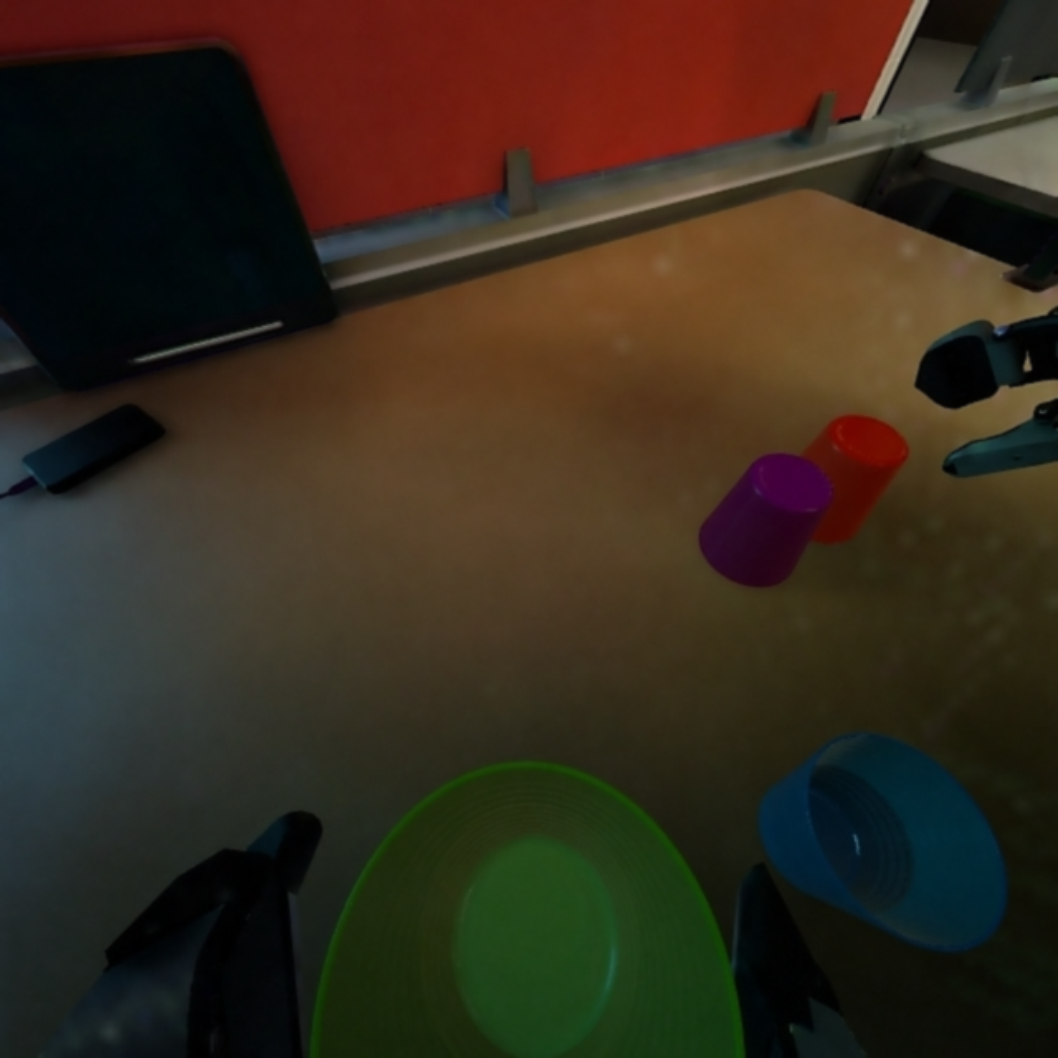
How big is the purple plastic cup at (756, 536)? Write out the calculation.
Physical size ≈ 10.3 cm
Opposite edges: (724, 576), (816, 464)
Apparent size = sqrt((816 - 724)^2 + (576 - 464)^2) = 145 px
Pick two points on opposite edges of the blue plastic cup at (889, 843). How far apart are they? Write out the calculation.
Physical size ≈ 7.9 cm
Opposite edges: (855, 915), (930, 758)
Apparent size = sqrt((930 - 855)^2 + (915 - 758)^2) = 174 px
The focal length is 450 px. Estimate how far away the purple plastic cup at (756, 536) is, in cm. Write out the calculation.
Distance = focal length * physical size / apparent size = 450 * 10.3 / 145 = 32.0 cm
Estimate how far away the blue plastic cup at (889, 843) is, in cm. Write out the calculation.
Distance = focal length * physical size / apparent size = 450 * 7.9 / 174 = 20.4 cm
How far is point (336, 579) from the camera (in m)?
0.362
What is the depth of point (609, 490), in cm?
41.5
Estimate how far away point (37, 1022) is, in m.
0.219
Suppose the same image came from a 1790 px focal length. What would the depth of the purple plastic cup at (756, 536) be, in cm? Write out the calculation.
Distance = focal length * physical size / apparent size = 1790 * 10.3 / 145 = 127.2 cm
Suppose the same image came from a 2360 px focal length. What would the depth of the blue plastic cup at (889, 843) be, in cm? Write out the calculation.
Distance = focal length * physical size / apparent size = 2360 * 7.9 / 174 = 107.1 cm
